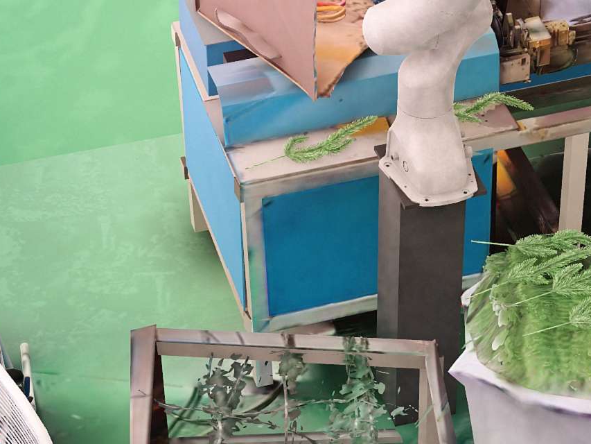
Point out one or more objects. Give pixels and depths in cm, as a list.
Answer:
- green pine sprig (511, 279): 420.0 cm
- metal frame stand (142, 424): 406.0 cm
- clamp mechanism (551, 51): 472.1 cm

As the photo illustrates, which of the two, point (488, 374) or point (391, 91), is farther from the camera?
point (391, 91)

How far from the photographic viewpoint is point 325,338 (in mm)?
4305

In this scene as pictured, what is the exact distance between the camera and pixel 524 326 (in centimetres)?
409.2

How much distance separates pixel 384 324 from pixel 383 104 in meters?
0.473

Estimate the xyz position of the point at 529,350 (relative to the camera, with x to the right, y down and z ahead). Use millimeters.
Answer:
(448, 246, 4063)

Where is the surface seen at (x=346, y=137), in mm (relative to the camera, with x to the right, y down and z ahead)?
(105, -175, 4415)

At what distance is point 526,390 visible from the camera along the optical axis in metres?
4.025

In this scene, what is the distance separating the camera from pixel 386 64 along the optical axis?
14.636ft

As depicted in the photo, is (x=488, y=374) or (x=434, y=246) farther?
(x=434, y=246)

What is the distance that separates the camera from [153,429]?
173.84 inches

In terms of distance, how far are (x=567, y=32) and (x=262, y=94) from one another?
747 mm

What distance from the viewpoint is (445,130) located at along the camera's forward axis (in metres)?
4.178

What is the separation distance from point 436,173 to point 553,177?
3.591 ft

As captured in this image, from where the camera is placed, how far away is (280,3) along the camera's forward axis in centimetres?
427.3

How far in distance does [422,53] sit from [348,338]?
606 mm

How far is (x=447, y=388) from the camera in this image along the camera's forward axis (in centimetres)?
462.1
